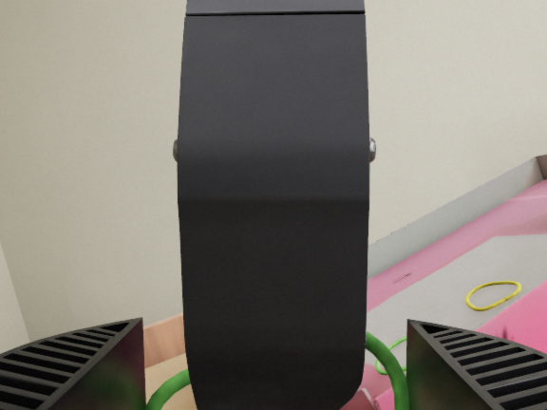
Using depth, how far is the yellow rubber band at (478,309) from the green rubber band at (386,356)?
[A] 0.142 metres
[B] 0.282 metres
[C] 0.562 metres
B
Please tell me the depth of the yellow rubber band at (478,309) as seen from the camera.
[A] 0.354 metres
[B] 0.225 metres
A
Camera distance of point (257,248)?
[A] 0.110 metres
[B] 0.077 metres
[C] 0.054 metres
B
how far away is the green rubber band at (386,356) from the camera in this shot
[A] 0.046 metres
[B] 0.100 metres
B
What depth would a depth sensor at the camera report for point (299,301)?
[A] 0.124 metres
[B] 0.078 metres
B
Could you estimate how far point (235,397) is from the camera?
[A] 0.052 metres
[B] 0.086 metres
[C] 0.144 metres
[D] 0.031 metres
B
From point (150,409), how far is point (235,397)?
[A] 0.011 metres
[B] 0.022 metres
B
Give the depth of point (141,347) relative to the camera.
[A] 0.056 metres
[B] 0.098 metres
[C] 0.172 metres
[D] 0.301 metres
B
